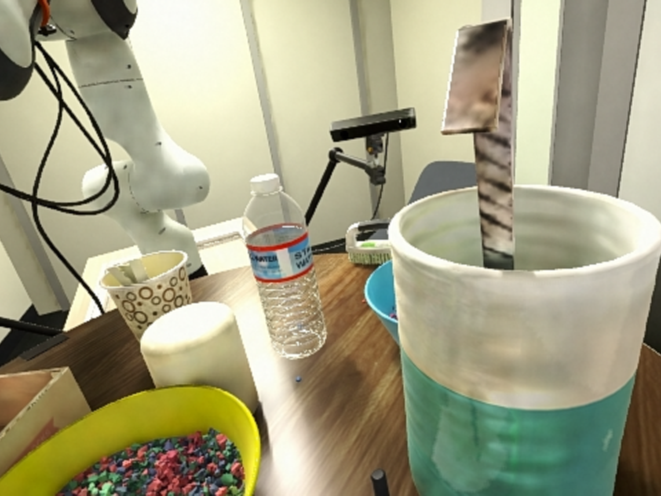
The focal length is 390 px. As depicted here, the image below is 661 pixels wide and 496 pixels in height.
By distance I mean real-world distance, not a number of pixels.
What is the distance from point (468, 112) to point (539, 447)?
0.172m

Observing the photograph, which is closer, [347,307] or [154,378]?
[154,378]

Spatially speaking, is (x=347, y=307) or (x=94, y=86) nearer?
(x=347, y=307)

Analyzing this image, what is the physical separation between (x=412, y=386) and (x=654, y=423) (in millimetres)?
218

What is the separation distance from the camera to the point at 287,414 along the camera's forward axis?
36.3cm

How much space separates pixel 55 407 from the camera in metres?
0.360

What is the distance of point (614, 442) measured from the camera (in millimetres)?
196

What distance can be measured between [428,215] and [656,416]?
0.814ft

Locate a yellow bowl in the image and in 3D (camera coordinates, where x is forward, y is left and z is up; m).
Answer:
(211, 405), at (0.310, 0.091, -0.122)

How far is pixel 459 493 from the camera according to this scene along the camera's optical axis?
0.723 feet

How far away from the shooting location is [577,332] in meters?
0.156

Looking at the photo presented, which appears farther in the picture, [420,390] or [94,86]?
[94,86]

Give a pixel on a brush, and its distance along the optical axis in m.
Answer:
(360,254), 0.634 m

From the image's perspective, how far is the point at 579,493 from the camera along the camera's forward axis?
0.197 m

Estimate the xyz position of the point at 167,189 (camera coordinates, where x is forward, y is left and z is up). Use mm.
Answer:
(765, 308, 112)

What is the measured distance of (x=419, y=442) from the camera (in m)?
0.240

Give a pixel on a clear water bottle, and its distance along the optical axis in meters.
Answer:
(269, 256), 0.379 meters

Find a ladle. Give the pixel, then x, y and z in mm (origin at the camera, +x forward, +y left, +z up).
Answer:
[478, 87], at (90, -35, 38)

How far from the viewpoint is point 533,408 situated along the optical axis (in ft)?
0.572

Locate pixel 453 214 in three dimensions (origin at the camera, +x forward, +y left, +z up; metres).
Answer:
(0.262, -0.084, 0.023)
